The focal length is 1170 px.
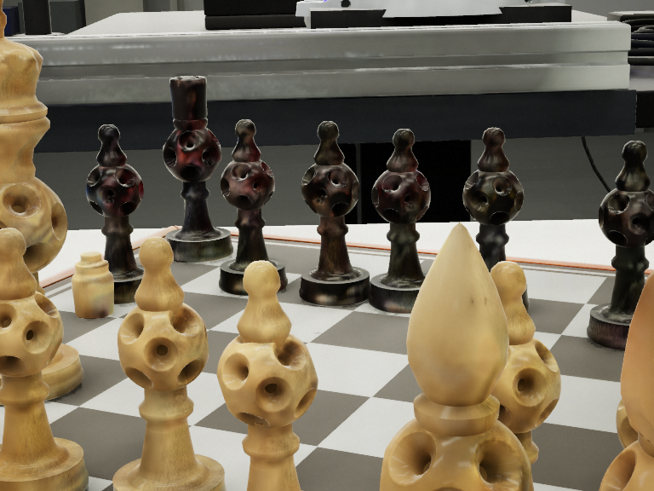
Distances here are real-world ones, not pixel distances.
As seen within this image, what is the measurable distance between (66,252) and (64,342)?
0.674 feet

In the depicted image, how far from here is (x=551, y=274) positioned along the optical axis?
0.479m

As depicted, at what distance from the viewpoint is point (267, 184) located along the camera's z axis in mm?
452

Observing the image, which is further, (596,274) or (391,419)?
(596,274)

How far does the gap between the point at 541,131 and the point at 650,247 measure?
0.175m

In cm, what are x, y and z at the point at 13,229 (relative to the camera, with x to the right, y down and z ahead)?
(-7.4, -0.4, 27.7)

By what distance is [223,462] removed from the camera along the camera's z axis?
309 mm

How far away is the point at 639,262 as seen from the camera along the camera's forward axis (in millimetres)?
387

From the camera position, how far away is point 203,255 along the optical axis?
506mm

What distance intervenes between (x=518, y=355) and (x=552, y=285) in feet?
0.770

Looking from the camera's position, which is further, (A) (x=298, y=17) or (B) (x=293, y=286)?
(A) (x=298, y=17)

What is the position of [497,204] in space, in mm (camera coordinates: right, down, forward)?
(60, -15, 414)

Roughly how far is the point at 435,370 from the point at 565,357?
213 mm

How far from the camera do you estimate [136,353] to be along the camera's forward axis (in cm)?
26.3

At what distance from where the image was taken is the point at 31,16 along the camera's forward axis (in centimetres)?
111.8

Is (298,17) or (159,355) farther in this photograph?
(298,17)

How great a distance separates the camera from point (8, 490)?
280 mm

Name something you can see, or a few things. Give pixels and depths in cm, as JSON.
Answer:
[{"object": "tan pawn", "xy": [145, 347], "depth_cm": 26.2}, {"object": "tan bishop", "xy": [447, 310], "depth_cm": 17.8}, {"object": "black pawn", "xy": [504, 198], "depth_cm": 41.4}]
